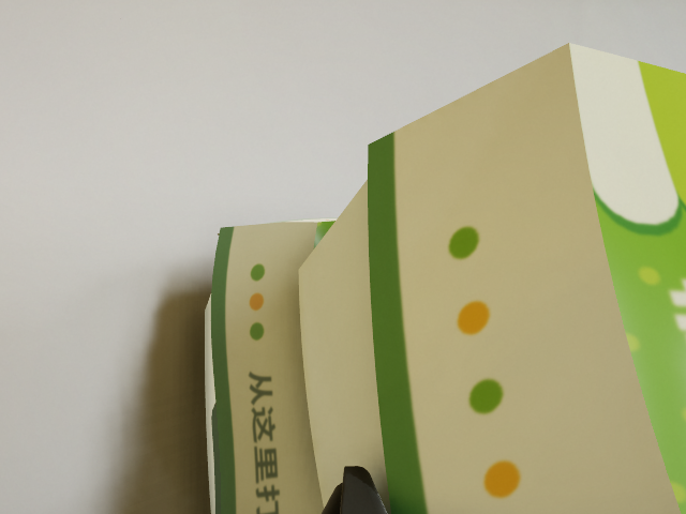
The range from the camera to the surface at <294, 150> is 25 centimetres.
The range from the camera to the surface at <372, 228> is 11 centimetres.
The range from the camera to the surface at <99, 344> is 20 centimetres.
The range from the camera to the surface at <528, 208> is 9 centimetres.
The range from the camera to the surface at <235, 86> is 24 centimetres.
